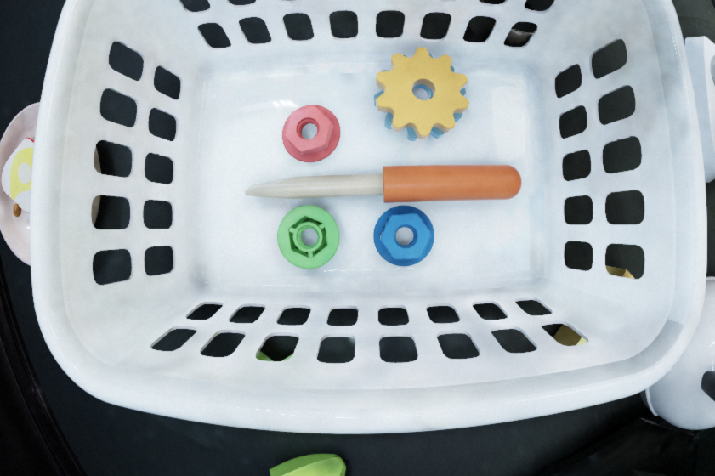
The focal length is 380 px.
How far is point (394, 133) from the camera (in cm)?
21.6
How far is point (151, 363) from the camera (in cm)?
11.6
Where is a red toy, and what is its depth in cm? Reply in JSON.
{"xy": [326, 146], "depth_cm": 20.8}
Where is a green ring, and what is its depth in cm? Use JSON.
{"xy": [291, 252], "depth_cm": 19.9}
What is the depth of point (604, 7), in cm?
14.5
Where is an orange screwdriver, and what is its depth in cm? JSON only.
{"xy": [434, 178], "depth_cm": 19.6}
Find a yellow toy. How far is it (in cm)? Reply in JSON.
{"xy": [420, 110], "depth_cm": 19.8}
